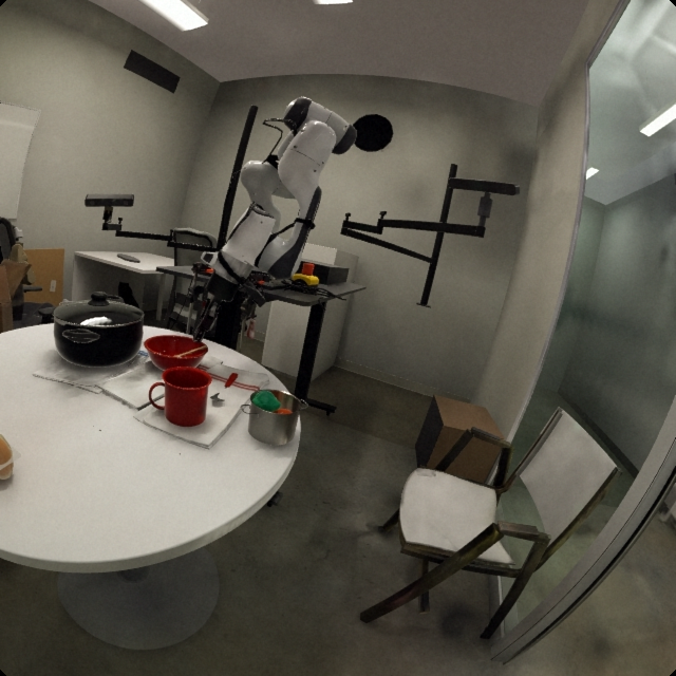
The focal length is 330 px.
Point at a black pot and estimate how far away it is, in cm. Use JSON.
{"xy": [105, 346], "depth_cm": 58.2}
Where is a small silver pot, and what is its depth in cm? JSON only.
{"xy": [263, 427], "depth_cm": 53.0}
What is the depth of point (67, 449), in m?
0.350
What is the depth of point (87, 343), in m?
0.554
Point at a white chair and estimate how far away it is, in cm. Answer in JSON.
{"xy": [440, 509], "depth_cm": 90.4}
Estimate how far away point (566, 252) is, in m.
1.337
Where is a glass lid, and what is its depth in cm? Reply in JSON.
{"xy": [108, 312], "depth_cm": 61.4}
